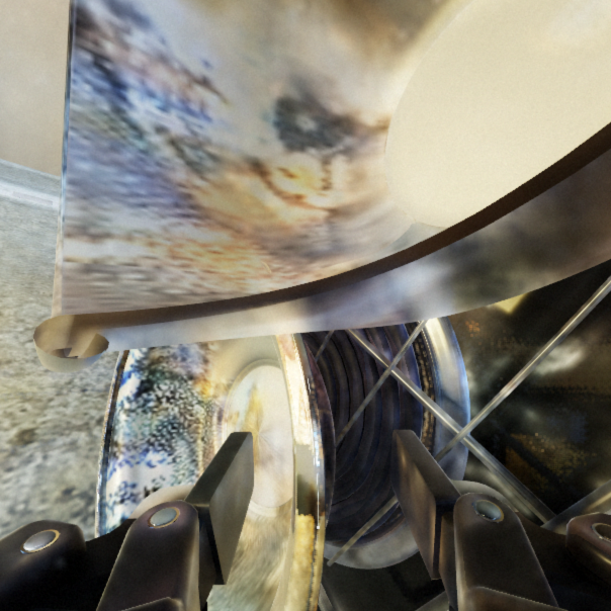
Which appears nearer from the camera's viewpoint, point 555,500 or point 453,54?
point 555,500

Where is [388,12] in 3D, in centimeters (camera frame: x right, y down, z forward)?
(3.9, -12.9, 14.5)

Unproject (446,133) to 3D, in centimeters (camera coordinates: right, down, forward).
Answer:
(6.2, -7.2, 13.0)

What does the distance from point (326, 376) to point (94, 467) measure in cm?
27.5

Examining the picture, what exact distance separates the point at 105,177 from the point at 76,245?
1.48 inches

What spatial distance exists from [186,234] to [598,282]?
151 mm

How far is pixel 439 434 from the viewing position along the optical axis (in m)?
0.130

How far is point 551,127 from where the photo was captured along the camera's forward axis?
0.330 ft

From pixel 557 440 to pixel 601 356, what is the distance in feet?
0.115

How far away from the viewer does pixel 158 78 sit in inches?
5.17

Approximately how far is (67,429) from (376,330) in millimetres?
352

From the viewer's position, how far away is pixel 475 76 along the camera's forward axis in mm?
124

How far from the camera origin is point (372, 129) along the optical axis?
0.158 metres

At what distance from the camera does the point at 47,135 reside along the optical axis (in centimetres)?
87.5

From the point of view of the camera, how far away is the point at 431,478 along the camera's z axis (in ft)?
0.211

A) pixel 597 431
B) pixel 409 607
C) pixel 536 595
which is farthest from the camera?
pixel 409 607

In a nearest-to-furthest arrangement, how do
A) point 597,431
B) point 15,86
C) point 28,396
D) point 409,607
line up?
point 597,431, point 409,607, point 28,396, point 15,86

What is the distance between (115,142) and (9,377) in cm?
36.9

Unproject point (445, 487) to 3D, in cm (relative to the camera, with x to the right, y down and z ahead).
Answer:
(3.3, 4.4, 6.1)

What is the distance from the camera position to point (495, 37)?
12.1cm

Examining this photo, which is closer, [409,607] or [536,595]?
[536,595]

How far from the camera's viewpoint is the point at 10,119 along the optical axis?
0.831 metres

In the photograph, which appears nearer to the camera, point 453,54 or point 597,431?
point 597,431
